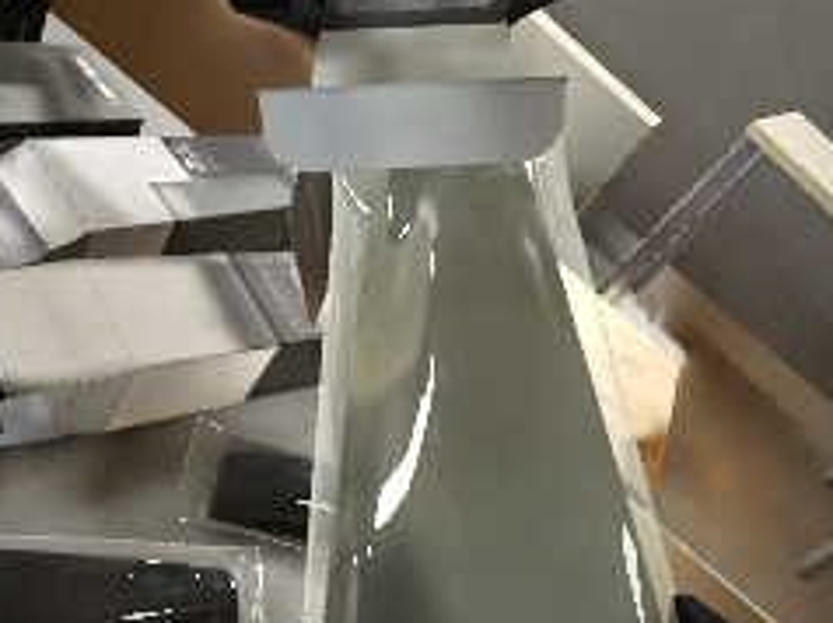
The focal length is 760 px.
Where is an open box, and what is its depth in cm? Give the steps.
Location: (201, 323)
Endpoints: (81, 259), (106, 430)
Size in the image = √((106 - 81)² + (430 - 259)²) = 173 px
True size ≈ 7.8 cm
Distance = focal length × true size / size in the image = 760 × 7.8 / 173 = 34.3 cm
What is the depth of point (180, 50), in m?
1.369
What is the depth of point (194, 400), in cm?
37.5
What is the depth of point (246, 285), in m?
0.393
